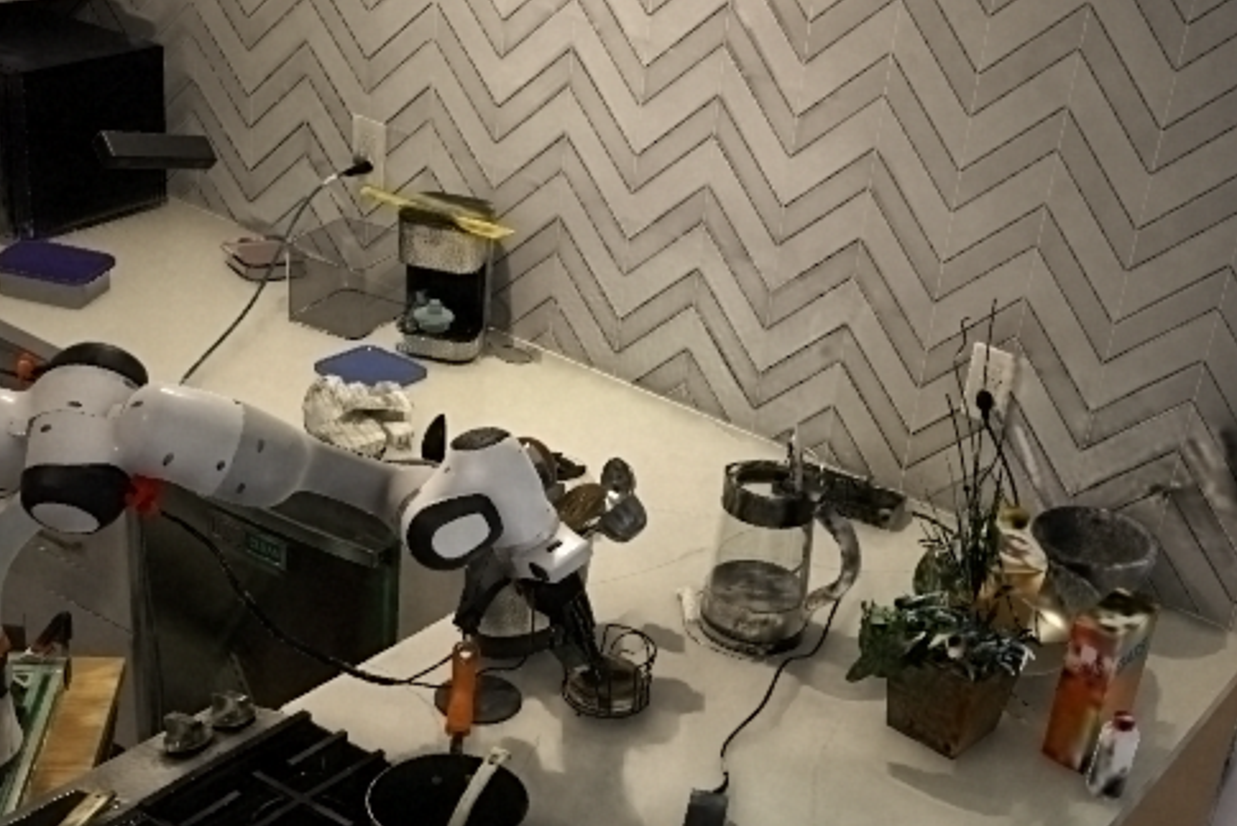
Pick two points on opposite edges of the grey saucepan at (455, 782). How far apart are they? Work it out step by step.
Actual size ≈ 15.8 cm
Opposite edges: (368, 793), (515, 775)
Size in the image = sqrt((515 - 368)^2 + (793 - 775)^2) = 148 px
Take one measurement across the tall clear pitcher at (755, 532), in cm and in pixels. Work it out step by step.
Actual size ≈ 24.3 cm
Opposite edges: (723, 472), (805, 623)
Size in the image = sqrt((805 - 723)^2 + (623 - 472)^2) = 172 px
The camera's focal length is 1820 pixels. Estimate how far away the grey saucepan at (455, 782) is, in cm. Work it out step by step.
Depth = focal length * actual size / size in the image = 1820 * 15.8 / 148 = 194.3 cm
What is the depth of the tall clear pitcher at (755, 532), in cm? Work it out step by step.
Depth = focal length * actual size / size in the image = 1820 * 24.3 / 172 = 257.1 cm
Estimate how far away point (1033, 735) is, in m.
2.501
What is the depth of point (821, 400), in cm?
308.0
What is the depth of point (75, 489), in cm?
191.9
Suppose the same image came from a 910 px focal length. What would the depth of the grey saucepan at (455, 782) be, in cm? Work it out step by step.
Depth = focal length * actual size / size in the image = 910 * 15.8 / 148 = 97.1 cm
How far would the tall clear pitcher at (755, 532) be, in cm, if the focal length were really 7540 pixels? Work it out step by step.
Depth = focal length * actual size / size in the image = 7540 * 24.3 / 172 = 1065.2 cm
